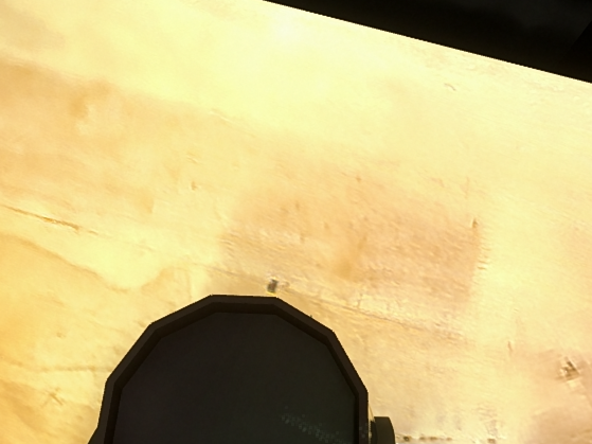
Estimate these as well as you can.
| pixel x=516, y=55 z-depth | 64.1 cm |
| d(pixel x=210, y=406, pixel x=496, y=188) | 20.6 cm |
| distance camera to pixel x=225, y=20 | 32.8 cm |
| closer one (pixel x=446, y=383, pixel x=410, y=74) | Pixel x=446, y=383 |
